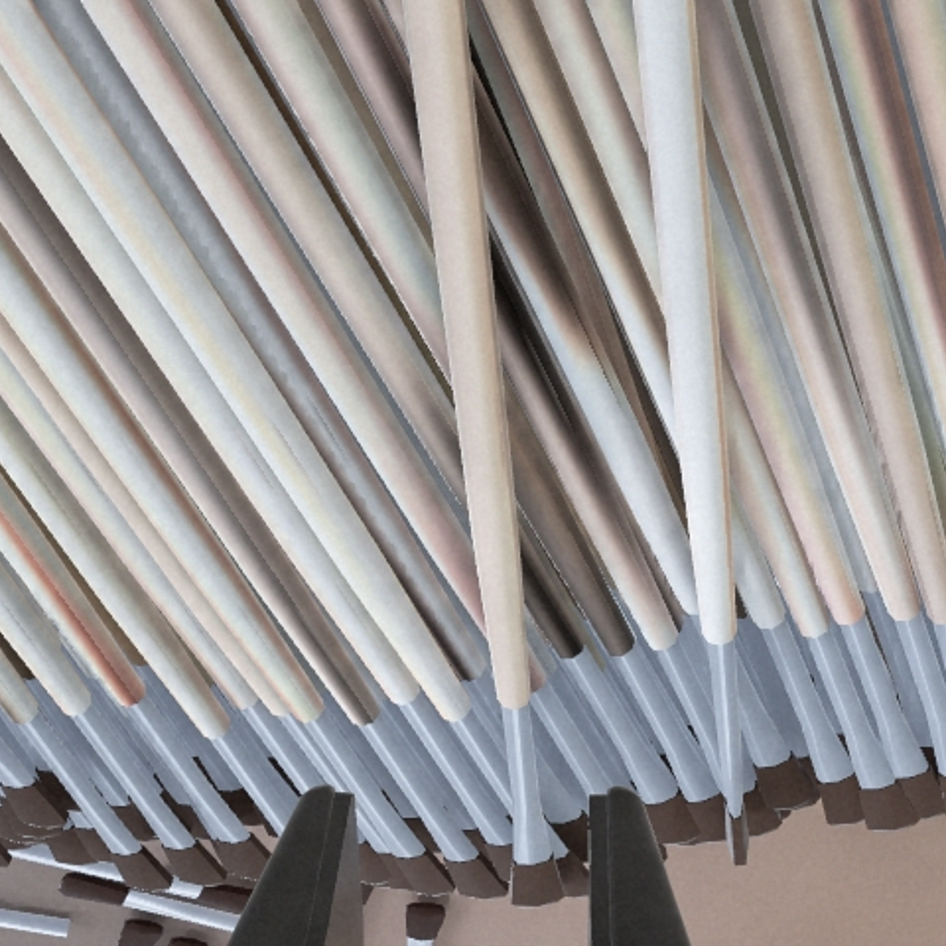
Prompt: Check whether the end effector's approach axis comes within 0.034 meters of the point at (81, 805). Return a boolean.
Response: false

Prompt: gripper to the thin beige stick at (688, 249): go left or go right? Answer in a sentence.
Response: Relative to my fingers, the thin beige stick at (688, 249) is on my right.

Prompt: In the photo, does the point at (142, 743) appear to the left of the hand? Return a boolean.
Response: true

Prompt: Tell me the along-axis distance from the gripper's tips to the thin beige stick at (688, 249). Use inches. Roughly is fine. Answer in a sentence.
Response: The gripper's remaining advance to be level with the thin beige stick at (688, 249) is 2 inches.

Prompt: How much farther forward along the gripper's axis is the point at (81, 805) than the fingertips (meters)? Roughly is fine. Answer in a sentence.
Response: Along the gripper's pointing direction, the point at (81, 805) lies ahead of the fingertips by 0.09 meters.

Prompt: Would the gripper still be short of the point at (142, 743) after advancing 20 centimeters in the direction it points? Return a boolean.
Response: false

